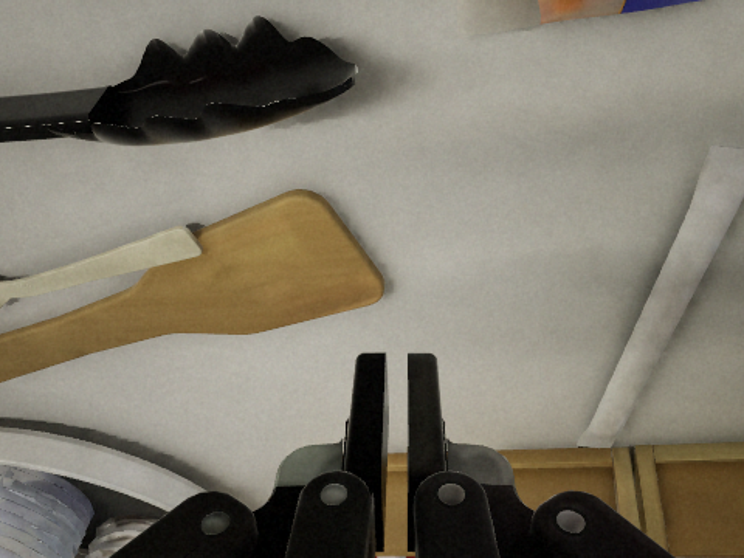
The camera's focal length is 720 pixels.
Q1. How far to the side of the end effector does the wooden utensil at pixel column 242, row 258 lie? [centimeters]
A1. 5.5 cm left

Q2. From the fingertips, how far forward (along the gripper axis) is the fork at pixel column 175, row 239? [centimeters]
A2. 9.5 cm

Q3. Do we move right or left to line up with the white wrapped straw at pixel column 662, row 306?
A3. right

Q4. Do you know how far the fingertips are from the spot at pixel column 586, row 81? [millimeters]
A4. 103 mm

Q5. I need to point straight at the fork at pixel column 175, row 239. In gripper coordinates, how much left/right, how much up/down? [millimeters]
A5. 77 mm left and 11 mm down

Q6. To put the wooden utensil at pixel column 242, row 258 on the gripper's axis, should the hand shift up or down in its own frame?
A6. down

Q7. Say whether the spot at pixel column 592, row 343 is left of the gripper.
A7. no

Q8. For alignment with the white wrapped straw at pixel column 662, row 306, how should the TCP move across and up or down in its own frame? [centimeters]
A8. 9.3 cm right and 3.2 cm down

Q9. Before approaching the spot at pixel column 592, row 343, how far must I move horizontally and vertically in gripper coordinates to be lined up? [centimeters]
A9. 7.7 cm right and 6.0 cm down

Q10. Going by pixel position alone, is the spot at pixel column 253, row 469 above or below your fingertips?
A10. below

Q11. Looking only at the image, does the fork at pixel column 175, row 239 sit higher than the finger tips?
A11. yes

